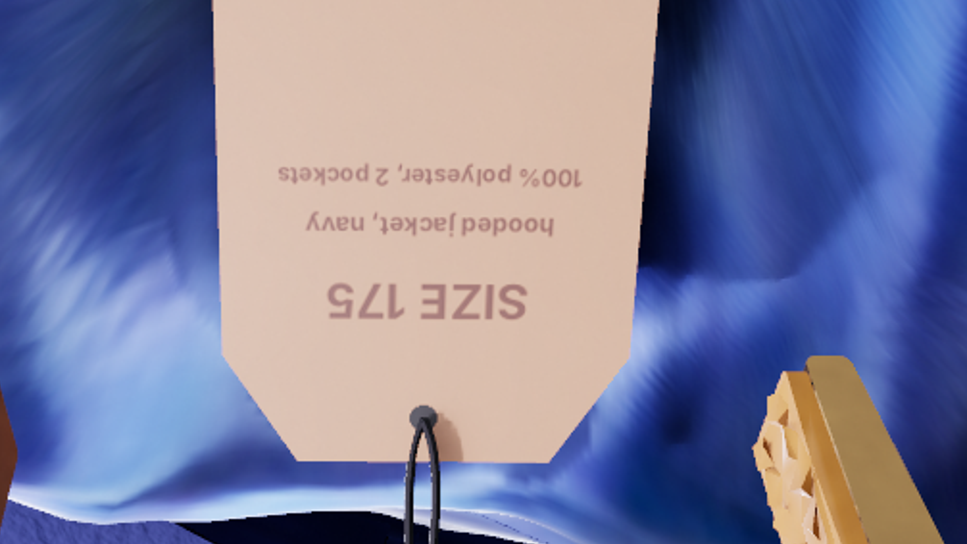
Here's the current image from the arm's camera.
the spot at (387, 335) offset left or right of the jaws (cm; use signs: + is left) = -0.2
